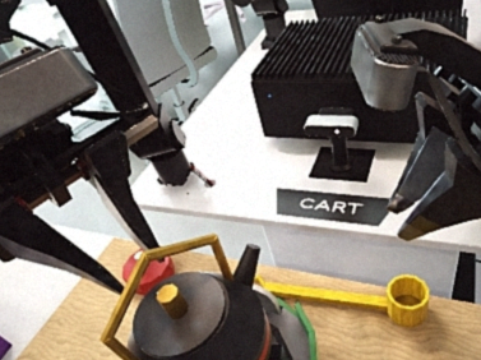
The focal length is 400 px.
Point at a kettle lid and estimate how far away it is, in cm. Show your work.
Pixel: (185, 327)
Edges: (143, 350), (214, 279)
Size in pixels = √((214 - 143)² + (350 - 279)²) = 100 px
Physical size ≈ 6.1 cm
Depth = focal length × physical size / size in pixels = 400 × 6.1 / 100 = 24.4 cm
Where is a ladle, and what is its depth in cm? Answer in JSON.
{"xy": [408, 294], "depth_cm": 41.2}
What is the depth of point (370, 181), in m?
0.65
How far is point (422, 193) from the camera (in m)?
0.30
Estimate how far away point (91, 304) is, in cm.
48.5
